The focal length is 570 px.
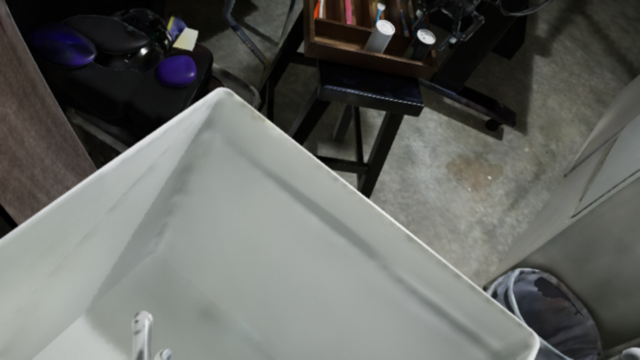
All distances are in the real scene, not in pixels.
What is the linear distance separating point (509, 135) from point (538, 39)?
694mm

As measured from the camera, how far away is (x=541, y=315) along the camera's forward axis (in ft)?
5.560

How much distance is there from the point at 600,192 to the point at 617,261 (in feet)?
0.603

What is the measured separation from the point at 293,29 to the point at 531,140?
1236 millimetres

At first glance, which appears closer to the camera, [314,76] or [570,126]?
[314,76]

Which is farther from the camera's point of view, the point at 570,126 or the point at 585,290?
the point at 570,126

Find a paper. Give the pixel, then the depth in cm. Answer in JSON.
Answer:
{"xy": [183, 42], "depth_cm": 146.0}

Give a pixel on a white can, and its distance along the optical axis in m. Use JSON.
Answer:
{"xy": [381, 32], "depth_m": 1.164}

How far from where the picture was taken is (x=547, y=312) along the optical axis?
1673 mm

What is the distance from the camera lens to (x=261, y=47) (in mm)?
2116

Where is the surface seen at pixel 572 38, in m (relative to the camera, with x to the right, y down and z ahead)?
(1.245, -0.696, 2.783)

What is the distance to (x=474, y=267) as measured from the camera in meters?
1.891

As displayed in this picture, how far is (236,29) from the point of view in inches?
64.84

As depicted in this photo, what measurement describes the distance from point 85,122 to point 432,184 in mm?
1167

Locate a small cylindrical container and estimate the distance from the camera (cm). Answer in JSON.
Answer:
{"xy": [416, 50], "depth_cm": 121.0}

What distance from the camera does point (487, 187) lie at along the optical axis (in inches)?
82.44

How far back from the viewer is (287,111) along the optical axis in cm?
199.5

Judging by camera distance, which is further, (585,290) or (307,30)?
(585,290)

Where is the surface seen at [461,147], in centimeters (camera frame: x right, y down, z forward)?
(54.0, -12.3, 215.9)

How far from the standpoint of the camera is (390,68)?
48.43 inches

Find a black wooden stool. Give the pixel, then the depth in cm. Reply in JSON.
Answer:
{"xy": [342, 77], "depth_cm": 118.9}
